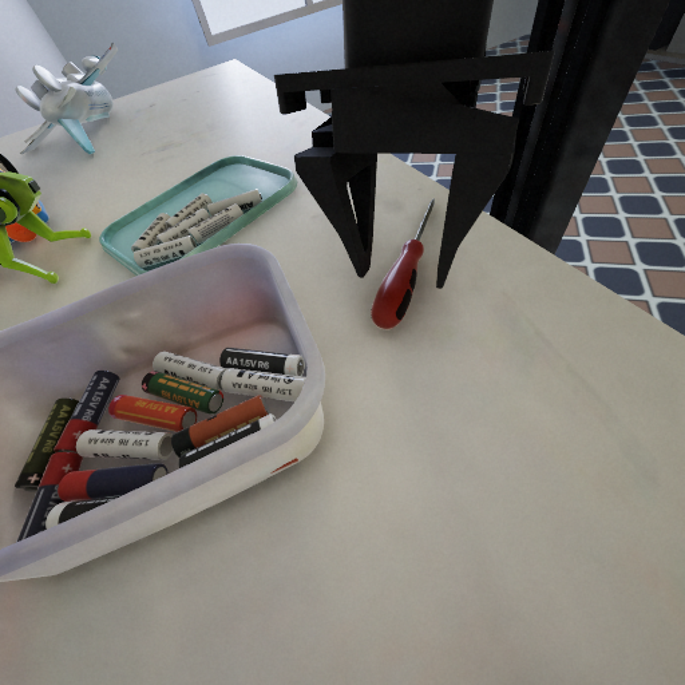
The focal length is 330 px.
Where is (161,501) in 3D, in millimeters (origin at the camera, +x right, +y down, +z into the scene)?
(-62, 54, 113)

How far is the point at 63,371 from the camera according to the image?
200mm

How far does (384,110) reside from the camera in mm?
125

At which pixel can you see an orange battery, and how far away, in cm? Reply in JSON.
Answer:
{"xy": [167, 419], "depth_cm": 17.4}

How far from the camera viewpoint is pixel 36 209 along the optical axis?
1.123 feet

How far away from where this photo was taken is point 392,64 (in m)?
0.115

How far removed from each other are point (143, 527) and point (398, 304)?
0.536 feet

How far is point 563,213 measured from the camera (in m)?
0.585

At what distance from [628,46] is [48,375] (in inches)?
26.61

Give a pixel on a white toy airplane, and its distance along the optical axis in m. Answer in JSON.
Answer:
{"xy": [83, 103], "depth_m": 0.482}

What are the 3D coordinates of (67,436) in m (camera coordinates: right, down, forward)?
(-0.148, 0.051, 0.177)

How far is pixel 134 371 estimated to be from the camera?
0.713ft

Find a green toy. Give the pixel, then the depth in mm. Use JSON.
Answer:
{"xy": [18, 200], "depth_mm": 268}

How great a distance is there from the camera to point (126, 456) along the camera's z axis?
17.0 centimetres

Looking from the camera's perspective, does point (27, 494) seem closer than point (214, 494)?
No

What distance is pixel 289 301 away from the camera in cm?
15.3

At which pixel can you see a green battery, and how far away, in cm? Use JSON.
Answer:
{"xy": [196, 398], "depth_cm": 17.9}

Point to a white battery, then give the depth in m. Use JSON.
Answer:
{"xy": [87, 442], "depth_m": 0.173}

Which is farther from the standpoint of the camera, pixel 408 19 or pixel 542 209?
pixel 542 209

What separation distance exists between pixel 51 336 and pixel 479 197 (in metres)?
0.231

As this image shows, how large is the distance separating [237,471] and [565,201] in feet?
2.195

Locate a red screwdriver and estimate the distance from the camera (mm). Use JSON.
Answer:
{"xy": [403, 273], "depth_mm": 204}

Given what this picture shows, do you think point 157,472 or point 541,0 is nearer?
point 157,472
